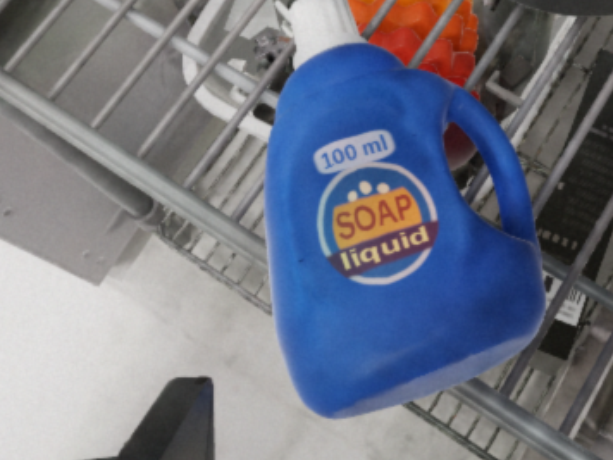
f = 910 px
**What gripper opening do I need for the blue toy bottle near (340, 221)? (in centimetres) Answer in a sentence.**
A gripper closing on the blue toy bottle near (340, 221) needs an opening of about 7.5 cm.

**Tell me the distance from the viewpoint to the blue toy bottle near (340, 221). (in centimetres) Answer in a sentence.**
The depth of the blue toy bottle near (340, 221) is 23.6 cm.

